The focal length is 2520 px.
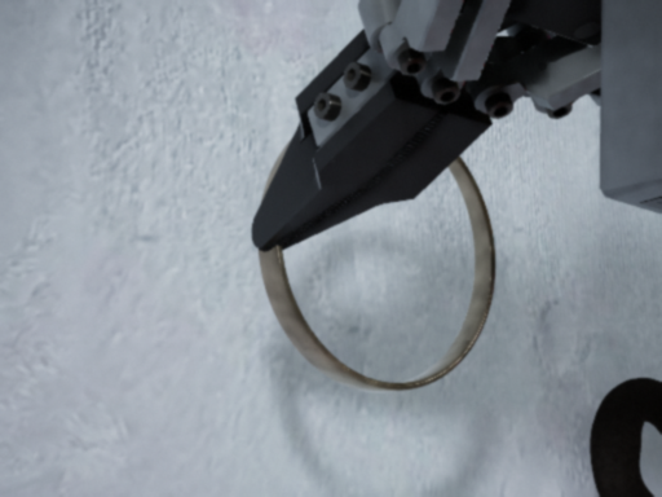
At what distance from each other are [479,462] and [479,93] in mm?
161

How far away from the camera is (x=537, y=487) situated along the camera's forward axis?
650 mm

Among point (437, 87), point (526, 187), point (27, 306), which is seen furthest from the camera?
point (526, 187)

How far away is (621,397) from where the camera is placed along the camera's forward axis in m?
0.662

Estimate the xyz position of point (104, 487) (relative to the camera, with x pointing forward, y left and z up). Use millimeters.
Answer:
(566, 51, -54)

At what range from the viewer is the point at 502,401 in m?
0.645

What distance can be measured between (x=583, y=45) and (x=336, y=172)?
0.057 metres

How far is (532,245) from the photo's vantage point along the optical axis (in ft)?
2.164

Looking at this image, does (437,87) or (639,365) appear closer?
(437,87)

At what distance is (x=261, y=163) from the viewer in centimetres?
60.4

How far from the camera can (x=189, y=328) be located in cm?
58.6

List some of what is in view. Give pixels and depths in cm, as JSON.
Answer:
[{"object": "bronze bangle", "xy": [485, 256], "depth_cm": 57.8}]

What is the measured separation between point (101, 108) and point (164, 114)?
1.7 centimetres

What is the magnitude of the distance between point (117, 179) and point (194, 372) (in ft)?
0.159

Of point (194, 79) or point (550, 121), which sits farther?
point (550, 121)

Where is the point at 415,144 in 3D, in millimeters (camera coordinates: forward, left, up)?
(510, -17, 21)

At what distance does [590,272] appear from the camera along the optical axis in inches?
26.56

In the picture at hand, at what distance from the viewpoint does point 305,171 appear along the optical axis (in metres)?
0.523
